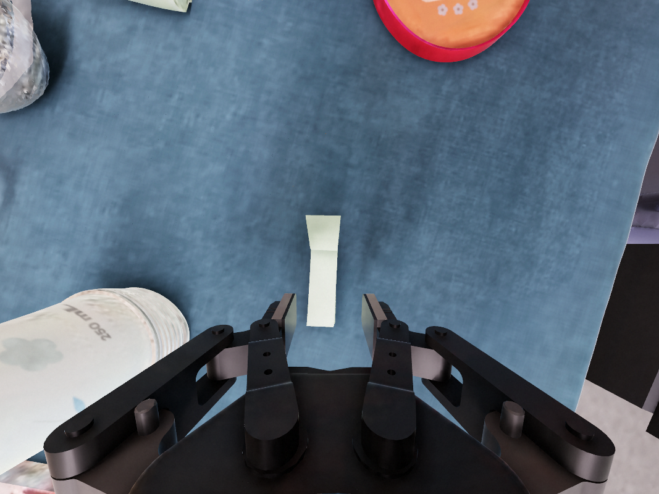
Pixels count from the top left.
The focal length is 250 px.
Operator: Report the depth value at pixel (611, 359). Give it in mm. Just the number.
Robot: 224
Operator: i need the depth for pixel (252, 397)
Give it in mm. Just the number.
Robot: 61
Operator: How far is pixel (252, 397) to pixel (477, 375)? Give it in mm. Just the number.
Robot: 71
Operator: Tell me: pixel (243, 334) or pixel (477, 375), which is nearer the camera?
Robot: pixel (477, 375)
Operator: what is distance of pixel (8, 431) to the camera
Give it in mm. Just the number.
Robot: 87
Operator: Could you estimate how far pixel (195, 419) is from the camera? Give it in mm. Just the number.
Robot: 88
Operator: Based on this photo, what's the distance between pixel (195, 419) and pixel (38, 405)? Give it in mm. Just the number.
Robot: 64
